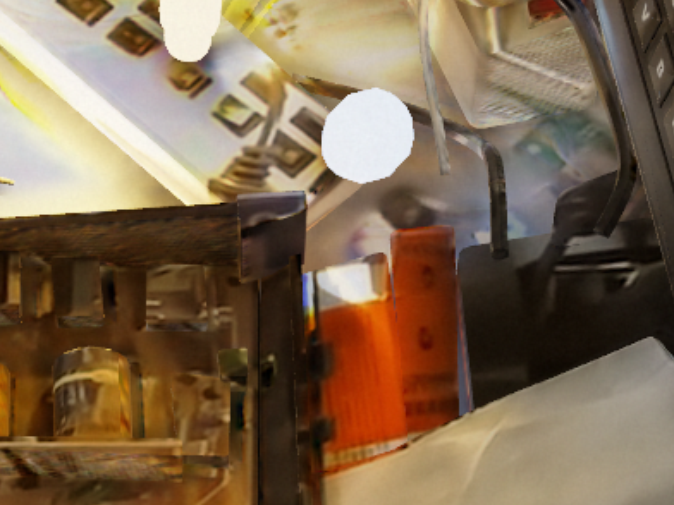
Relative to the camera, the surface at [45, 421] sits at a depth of 90.3 centimetres.
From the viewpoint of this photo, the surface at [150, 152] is 95.7 centimetres away.
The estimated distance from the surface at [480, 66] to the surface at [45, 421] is 17.5 centimetres.
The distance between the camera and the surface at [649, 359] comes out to 88.5 centimetres.
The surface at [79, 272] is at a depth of 92.0 centimetres.
